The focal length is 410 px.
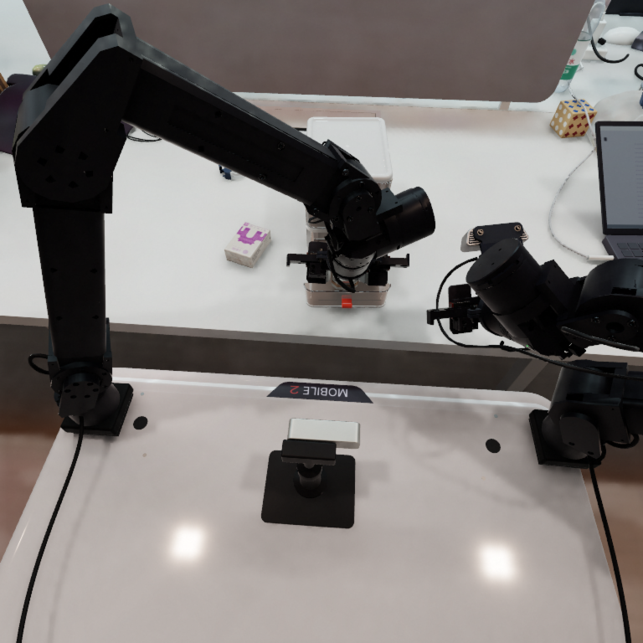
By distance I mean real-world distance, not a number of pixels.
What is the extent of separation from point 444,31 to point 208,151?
0.838m

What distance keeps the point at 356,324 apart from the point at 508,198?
44.7cm

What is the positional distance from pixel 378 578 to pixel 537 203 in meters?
0.733

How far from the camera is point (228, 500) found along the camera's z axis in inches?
19.75

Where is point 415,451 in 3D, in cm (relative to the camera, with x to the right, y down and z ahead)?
(12.2, 16.8, 53.7)

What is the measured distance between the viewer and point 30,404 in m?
1.371

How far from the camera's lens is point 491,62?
0.945 m

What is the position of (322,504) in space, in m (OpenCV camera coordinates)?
(0.002, 0.219, 0.496)

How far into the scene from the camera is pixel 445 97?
3.326ft

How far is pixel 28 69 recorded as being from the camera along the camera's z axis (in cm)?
114.6

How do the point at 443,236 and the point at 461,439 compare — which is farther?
the point at 443,236

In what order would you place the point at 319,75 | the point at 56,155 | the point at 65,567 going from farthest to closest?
1. the point at 319,75
2. the point at 65,567
3. the point at 56,155

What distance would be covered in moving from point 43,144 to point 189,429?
0.385 meters

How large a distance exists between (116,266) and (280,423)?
0.415 m

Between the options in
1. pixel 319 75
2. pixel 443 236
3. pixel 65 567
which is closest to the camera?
pixel 65 567

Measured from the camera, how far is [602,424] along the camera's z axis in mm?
430

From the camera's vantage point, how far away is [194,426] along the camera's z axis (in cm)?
55.5

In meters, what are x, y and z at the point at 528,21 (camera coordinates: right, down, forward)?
(0.438, -0.635, 0.877)

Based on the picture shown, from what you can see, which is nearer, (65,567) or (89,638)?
(89,638)

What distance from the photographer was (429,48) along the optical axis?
931 mm

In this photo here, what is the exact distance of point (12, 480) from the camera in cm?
123.1

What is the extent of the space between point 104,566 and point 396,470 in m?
0.352
